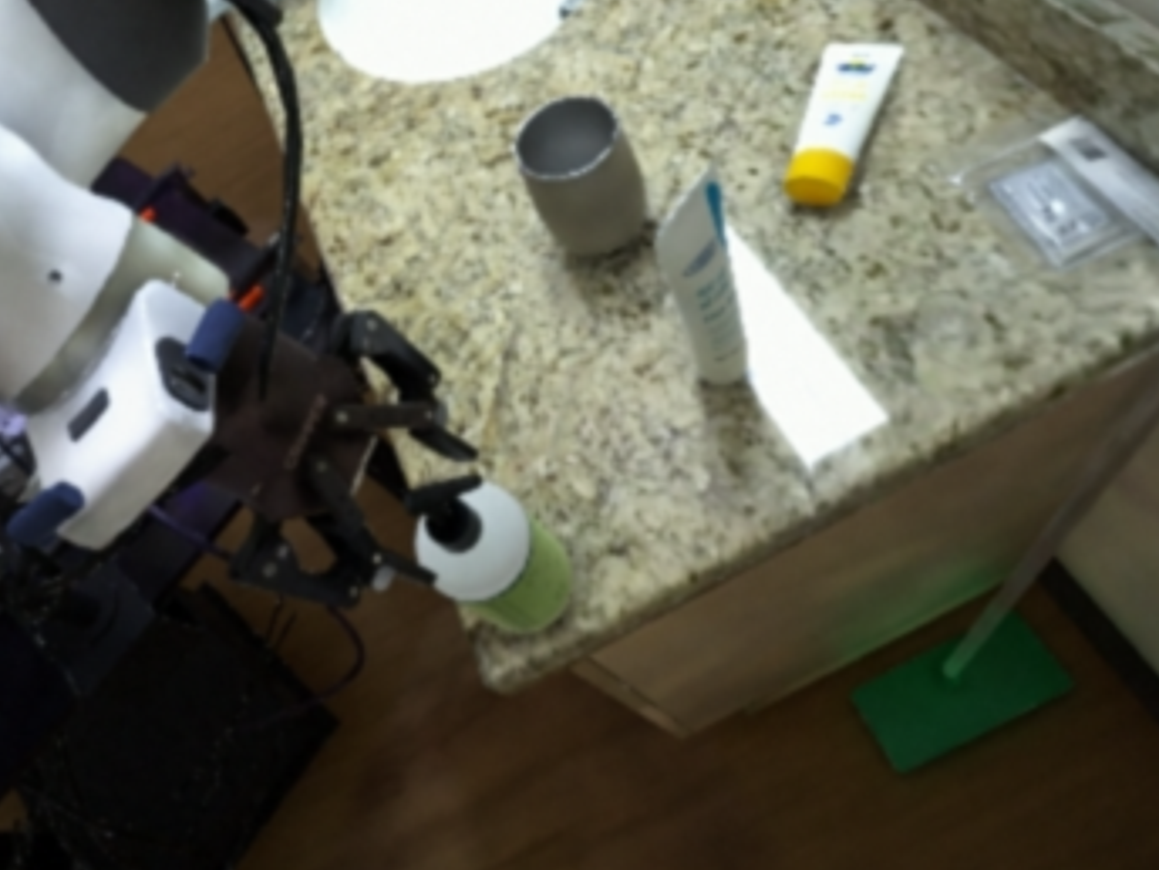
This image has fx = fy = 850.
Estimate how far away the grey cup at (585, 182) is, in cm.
65.1
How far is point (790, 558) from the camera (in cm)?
69.8
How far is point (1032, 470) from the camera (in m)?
0.783
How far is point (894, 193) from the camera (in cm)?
62.1
